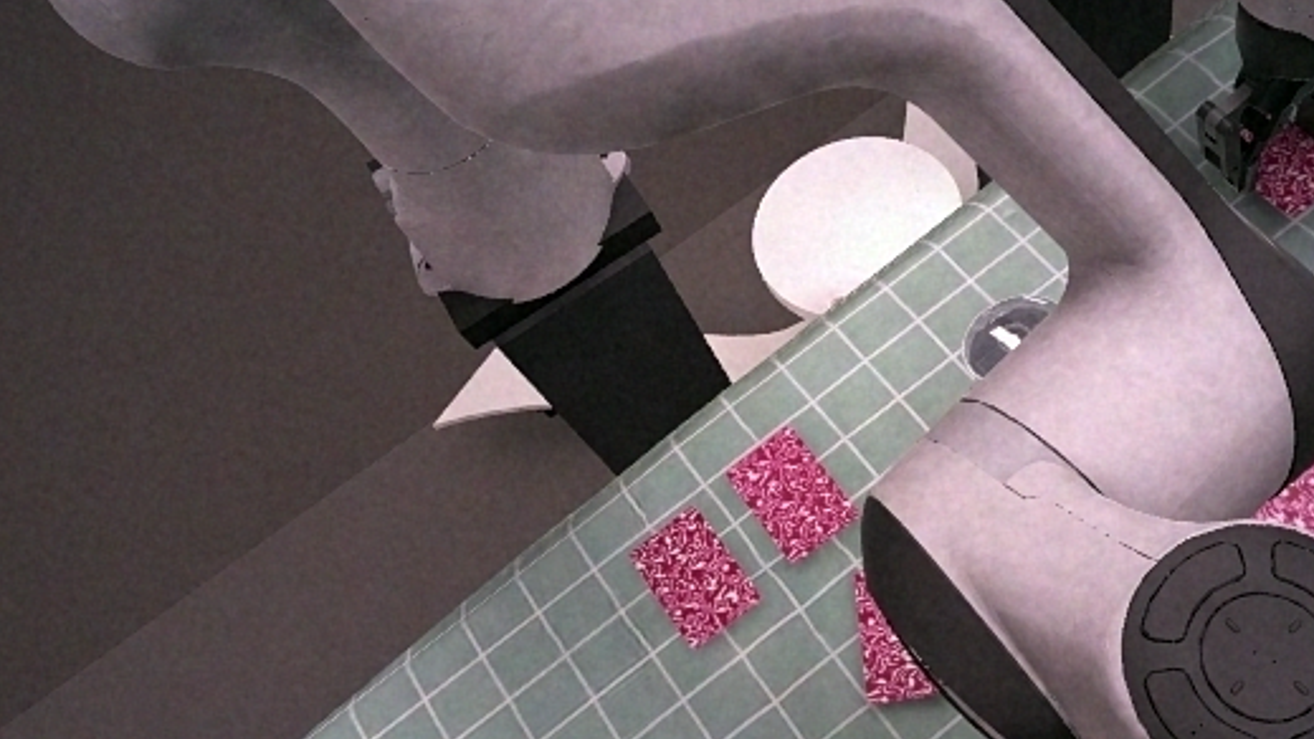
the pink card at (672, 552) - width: 6 cm
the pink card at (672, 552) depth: 82 cm
